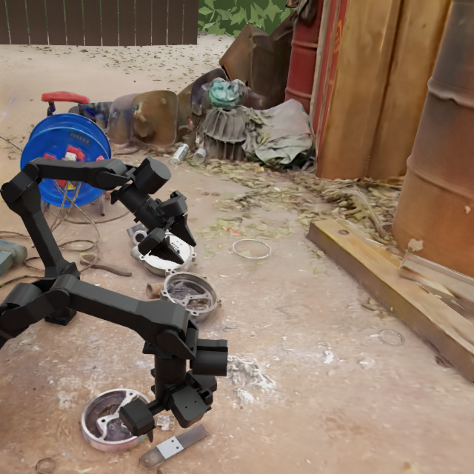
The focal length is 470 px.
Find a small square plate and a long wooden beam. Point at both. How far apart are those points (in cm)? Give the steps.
Small square plate: pixel (170, 449), depth ≈ 95.4 cm
Long wooden beam: pixel (429, 324), depth ≈ 131.7 cm
Offset in the image plane ≈ 69.2 cm
Depth offset = 131.7 − 95.4 = 36.3 cm
Straight-line distance = √(offset in the image plane² + depth offset²) = √(69.2² + 36.3²) = 78.1 cm
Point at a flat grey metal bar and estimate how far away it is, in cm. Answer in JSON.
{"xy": [187, 440], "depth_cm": 98.0}
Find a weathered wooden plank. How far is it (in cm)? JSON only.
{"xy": [466, 289], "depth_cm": 144.0}
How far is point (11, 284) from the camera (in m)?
1.414
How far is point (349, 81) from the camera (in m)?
2.232
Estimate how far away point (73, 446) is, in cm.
94.9
